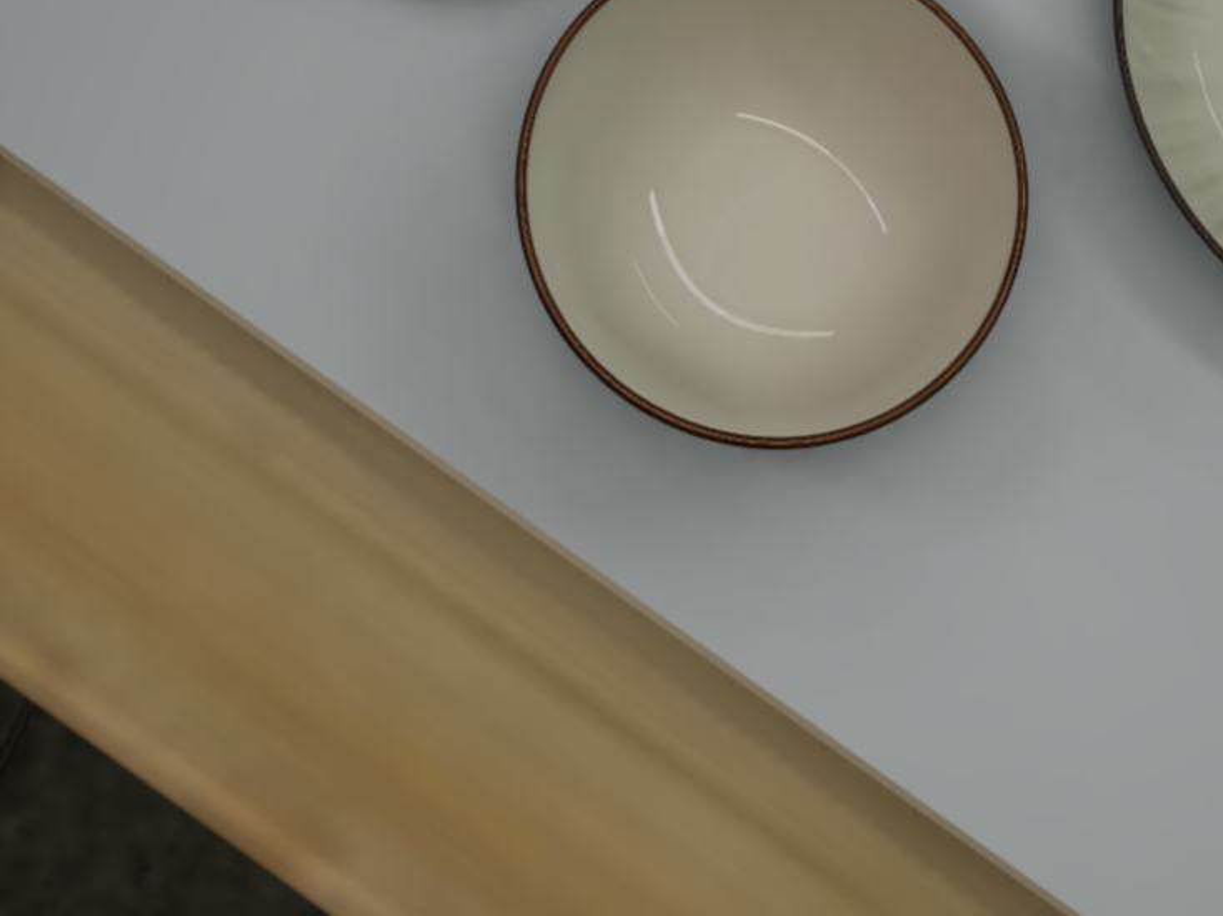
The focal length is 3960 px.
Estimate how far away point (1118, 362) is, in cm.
94.0
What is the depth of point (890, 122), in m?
0.933
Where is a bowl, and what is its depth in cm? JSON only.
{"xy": [673, 224], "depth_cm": 93.5}
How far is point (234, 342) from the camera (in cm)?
95.1
